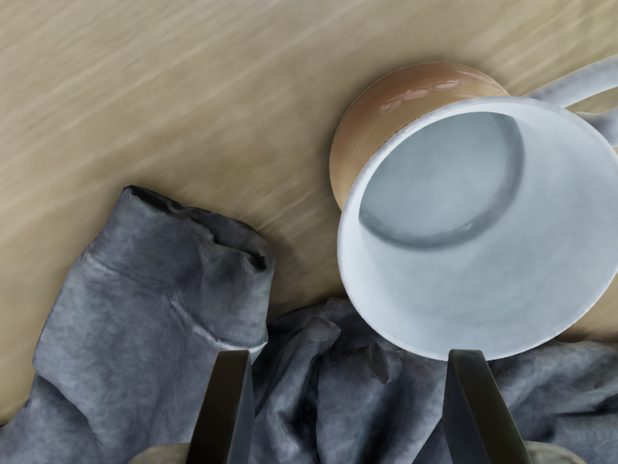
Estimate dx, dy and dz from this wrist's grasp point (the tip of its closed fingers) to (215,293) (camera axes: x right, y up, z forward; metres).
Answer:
(-0.053, 0.006, 0.122)

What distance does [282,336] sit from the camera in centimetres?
28.7

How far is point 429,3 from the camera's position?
0.224m

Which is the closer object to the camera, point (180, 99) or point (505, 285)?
point (505, 285)

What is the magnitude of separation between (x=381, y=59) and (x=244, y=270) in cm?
11.0

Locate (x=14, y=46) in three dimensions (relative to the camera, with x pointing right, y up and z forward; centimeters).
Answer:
(-12.8, 8.1, 23.5)

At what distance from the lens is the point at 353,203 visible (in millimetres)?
166

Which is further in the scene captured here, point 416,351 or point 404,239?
point 404,239

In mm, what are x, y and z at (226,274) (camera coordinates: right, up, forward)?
(-39, -20, 249)

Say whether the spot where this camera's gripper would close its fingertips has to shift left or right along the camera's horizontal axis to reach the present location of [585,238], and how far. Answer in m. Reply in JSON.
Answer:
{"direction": "right", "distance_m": 0.085}

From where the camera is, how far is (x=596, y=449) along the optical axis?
240mm

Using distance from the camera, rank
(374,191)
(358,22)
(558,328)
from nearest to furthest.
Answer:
(558,328) < (358,22) < (374,191)

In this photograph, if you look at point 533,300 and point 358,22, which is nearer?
point 533,300

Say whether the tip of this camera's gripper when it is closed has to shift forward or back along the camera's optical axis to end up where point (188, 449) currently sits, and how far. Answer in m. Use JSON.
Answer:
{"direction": "back", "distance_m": 0.030}

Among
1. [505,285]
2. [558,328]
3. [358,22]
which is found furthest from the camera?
[358,22]

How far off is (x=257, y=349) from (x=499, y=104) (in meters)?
0.148

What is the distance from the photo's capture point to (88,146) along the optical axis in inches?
9.94

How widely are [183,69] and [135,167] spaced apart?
0.053 m

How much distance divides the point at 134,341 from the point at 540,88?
227mm

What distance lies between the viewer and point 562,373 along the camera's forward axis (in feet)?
0.841

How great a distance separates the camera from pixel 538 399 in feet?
0.830

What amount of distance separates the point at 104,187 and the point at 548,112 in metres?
0.201

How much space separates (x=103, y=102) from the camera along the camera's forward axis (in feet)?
0.802

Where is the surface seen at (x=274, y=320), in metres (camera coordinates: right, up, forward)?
(-0.018, -0.048, 0.286)

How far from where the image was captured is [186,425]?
0.246 metres

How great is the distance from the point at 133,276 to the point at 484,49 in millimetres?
198

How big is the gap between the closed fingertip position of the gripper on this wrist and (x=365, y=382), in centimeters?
11.1
